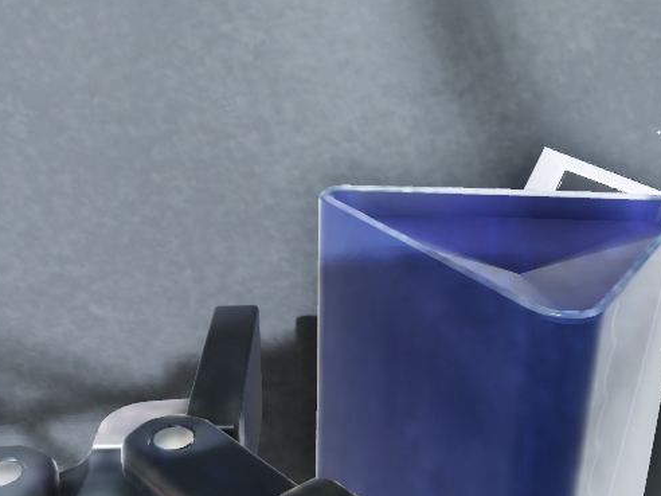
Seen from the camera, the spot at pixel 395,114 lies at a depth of 195 mm.
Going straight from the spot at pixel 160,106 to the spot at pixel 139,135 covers 8 mm.
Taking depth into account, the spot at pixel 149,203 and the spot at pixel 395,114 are 55 mm apart.
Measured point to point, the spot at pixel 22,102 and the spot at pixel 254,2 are 52 mm apart.
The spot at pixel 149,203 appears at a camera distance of 203 mm.
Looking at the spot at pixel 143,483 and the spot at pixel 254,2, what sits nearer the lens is the spot at pixel 143,483.
